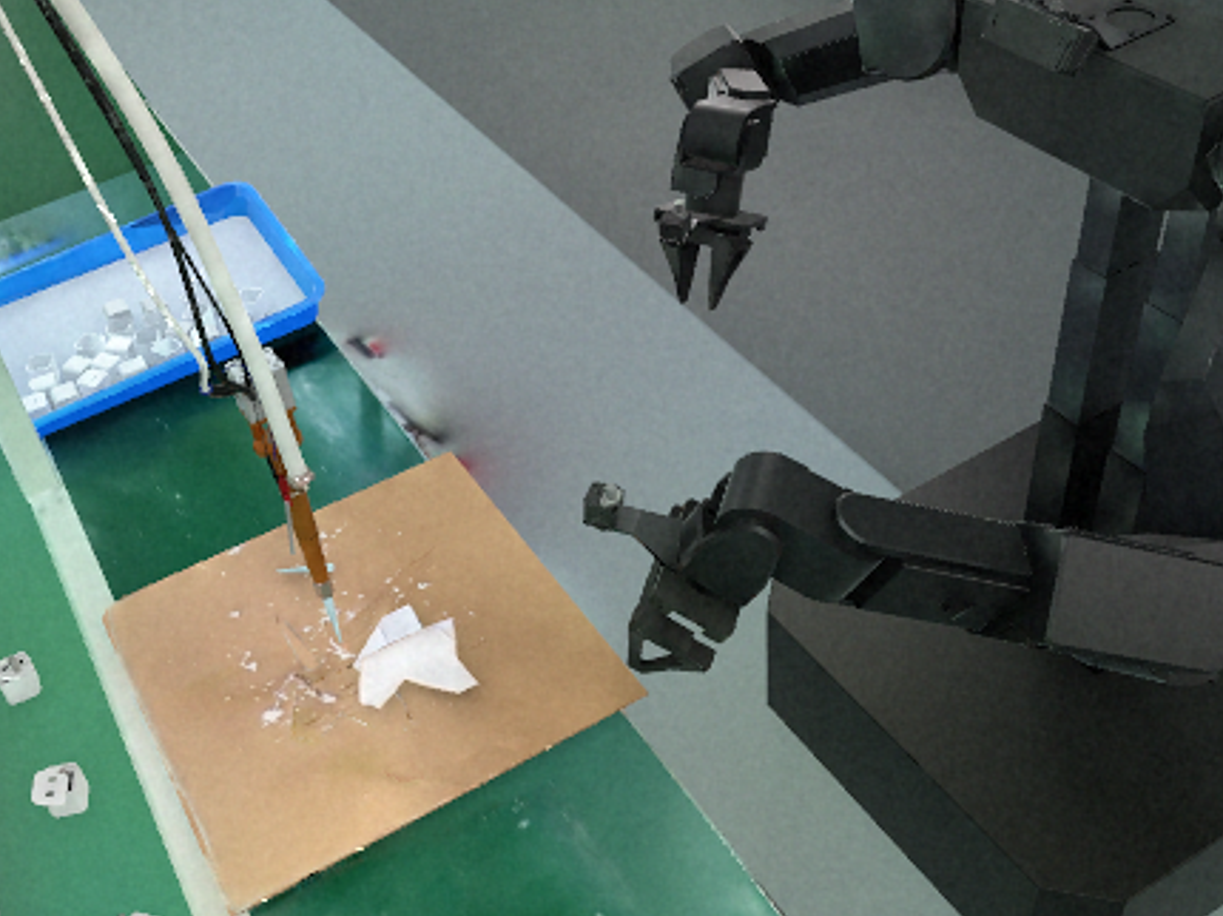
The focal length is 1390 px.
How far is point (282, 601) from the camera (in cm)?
134.0
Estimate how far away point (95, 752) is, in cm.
125.2
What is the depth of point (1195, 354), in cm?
104.4
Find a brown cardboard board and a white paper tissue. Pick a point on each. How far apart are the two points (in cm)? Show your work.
Brown cardboard board: at (285, 675), depth: about 127.1 cm
White paper tissue: at (428, 667), depth: about 125.0 cm
Offset in the image plane: about 13.1 cm
Depth offset = 127.1 - 125.0 = 2.1 cm
Total distance = sqrt(offset in the image plane^2 + depth offset^2) = sqrt(13.1^2 + 2.1^2) = 13.3 cm
